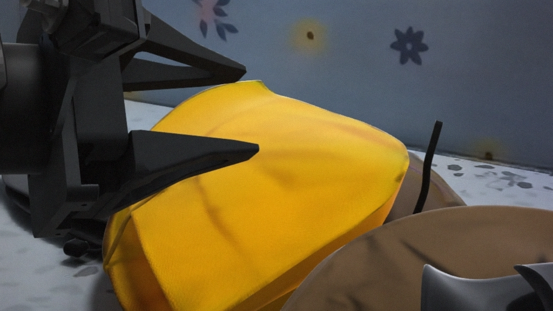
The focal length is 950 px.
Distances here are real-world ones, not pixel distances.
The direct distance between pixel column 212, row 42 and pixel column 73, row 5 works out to 27.3 inches.
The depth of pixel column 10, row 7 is 42.0 inches.
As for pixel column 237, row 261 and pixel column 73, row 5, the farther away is pixel column 237, row 261.
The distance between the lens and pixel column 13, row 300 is 23.3 inches.
